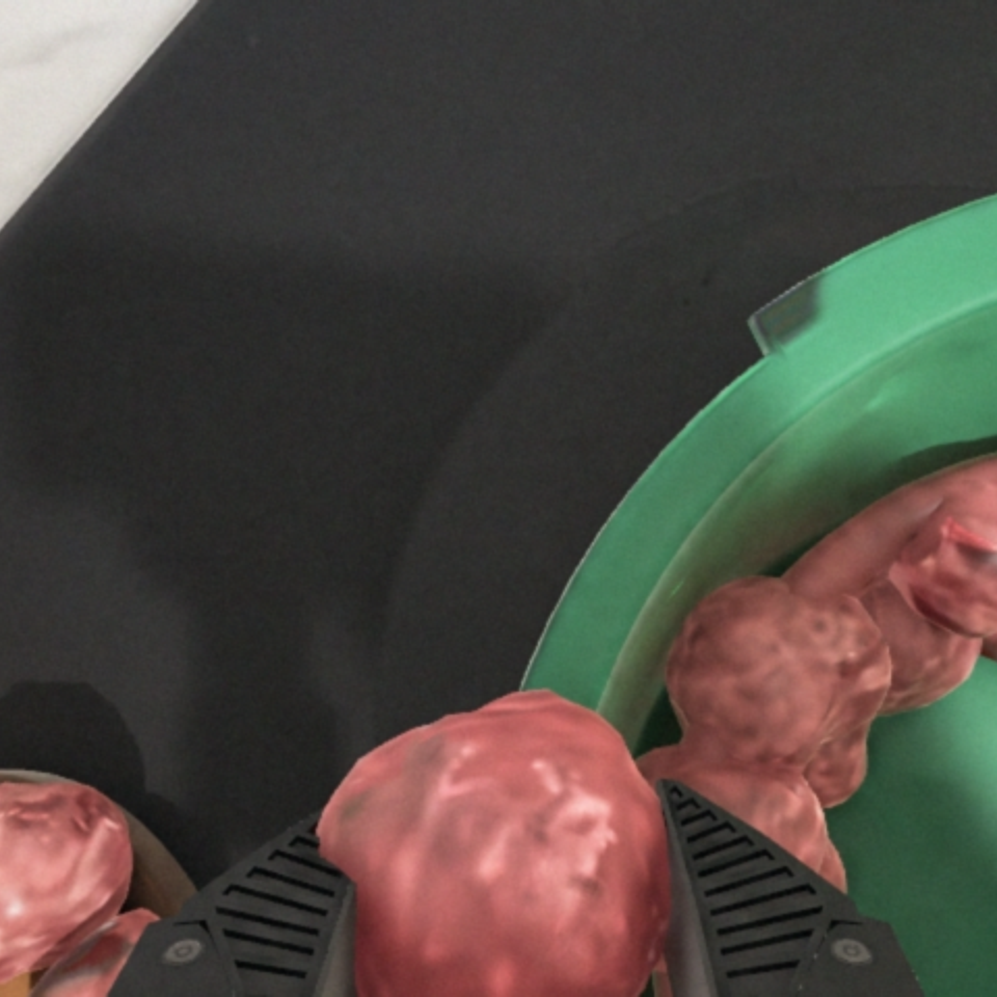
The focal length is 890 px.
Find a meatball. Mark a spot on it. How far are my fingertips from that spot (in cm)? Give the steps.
Where the fingertips would meet: pixel (524, 834), depth ≈ 17.8 cm
Meatball: pixel (553, 892), depth ≈ 13.6 cm
Ahead = object depth − fingertip depth = 13.6 − 17.8 = -4.2 cm
Right of the fingertips ≈ 0.5 cm
Down from the fingertips ≈ -0.7 cm
Total distance = √(ahead² + right² + down²) = √((-4.2)² + 0.5² + (-0.7)²) = 4.3 cm
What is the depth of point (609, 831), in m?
0.144
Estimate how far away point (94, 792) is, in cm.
32.6
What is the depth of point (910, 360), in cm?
26.5
